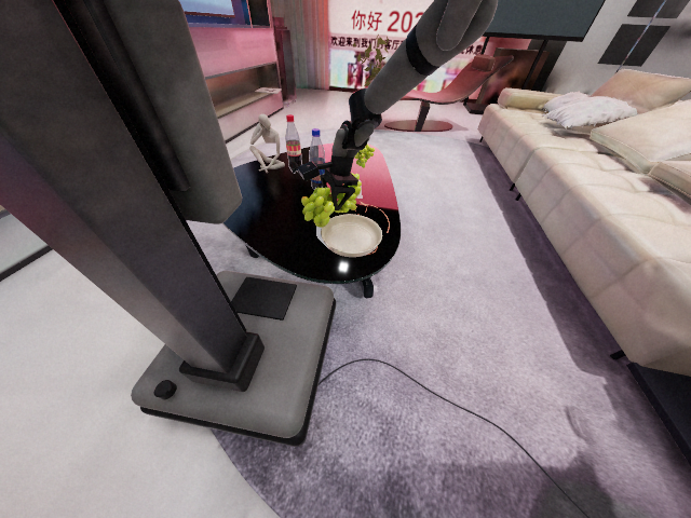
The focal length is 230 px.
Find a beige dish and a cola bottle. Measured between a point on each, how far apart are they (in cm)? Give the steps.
Beige dish: pixel (338, 232), depth ≈ 78.5 cm
Cola bottle: pixel (293, 131), depth ≈ 96.1 cm
Gap in the image plane ≈ 48.6 cm
Depth gap = 96.1 − 78.5 = 17.6 cm
Total distance = √(gap in the image plane² + depth gap²) = √(48.6² + 17.6²) = 51.7 cm
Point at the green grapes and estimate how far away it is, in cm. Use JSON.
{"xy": [314, 207], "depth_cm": 60.5}
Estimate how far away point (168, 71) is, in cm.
26.4
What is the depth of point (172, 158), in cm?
31.1
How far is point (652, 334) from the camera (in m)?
0.762
